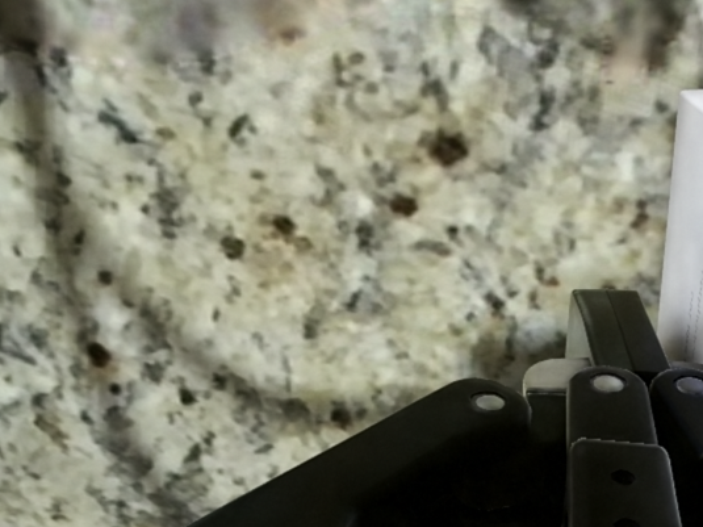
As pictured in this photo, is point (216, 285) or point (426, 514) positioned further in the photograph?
point (216, 285)

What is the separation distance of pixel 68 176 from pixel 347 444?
9.9 cm

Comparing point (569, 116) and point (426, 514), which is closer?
point (426, 514)

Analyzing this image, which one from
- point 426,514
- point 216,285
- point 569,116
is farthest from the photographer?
point 216,285

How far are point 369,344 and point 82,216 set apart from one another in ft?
0.215

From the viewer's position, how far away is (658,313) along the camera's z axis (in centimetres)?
17.1

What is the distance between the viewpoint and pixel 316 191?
173 millimetres

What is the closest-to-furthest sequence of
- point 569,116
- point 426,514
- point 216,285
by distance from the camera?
point 426,514 → point 569,116 → point 216,285

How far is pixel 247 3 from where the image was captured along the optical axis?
0.161 metres

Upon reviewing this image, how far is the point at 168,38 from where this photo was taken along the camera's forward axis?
0.165 metres

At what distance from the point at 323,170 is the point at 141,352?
60 millimetres

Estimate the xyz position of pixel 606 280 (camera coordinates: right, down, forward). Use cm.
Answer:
(5.4, 0.4, 17.2)

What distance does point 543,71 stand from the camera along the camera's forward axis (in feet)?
0.519

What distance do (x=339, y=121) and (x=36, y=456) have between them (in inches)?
4.34

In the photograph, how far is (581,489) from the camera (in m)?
0.089

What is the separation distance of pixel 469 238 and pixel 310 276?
35 millimetres

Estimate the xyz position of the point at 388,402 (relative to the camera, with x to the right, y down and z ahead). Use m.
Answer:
(0.009, 0.032, 0.189)

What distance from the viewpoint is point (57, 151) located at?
0.579ft

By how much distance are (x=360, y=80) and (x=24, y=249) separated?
0.264ft

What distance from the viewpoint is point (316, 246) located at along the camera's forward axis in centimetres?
17.7

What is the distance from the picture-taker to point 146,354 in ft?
0.628

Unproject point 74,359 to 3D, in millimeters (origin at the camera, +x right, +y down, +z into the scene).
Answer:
(-62, 22, 194)
